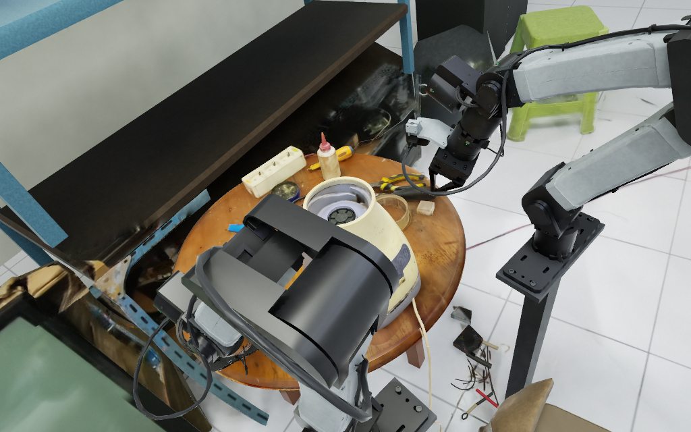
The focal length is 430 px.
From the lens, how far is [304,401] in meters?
0.438

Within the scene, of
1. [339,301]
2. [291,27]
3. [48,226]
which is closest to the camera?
[339,301]

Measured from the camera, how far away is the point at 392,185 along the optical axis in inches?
36.99

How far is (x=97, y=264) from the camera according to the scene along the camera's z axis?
894 mm

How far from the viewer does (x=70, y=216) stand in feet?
3.358

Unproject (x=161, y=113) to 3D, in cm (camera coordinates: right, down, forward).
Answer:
(-55.8, -31.0, 131.7)

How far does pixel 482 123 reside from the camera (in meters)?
0.667

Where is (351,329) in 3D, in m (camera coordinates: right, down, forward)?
(0.004, 0.072, 0.276)

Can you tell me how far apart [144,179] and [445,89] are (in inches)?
30.55

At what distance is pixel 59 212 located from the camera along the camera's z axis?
1.043 m

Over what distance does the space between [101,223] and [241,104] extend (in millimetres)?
509

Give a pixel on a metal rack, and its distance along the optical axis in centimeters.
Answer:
(98, 182), 110.6 centimeters

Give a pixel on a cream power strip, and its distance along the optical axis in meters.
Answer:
(279, 163), 1.037 meters

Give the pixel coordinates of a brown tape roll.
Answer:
[403,223]

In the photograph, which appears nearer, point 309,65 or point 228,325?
point 228,325

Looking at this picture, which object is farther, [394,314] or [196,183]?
[196,183]

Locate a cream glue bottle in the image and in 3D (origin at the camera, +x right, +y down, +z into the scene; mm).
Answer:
(328, 163), at (-37, -119, 970)

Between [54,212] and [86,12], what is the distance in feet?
1.743

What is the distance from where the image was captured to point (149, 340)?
24.93 inches

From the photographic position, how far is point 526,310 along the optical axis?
0.883 m

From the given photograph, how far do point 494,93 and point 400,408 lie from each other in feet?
1.481
